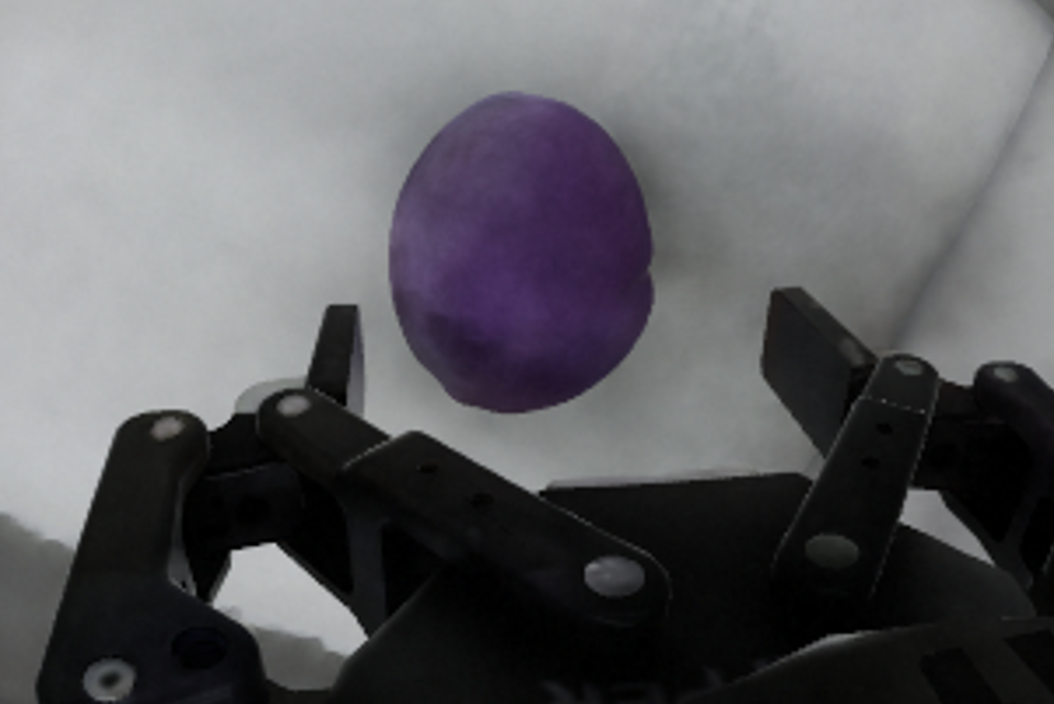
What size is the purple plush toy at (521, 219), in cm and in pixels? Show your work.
Actual size ≈ 7.9 cm
Endpoints: (521, 95), (521, 412)
Apparent size = 412 - 95 = 317 px
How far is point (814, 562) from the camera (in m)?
0.071
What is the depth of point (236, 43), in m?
0.214
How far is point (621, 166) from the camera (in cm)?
18.5
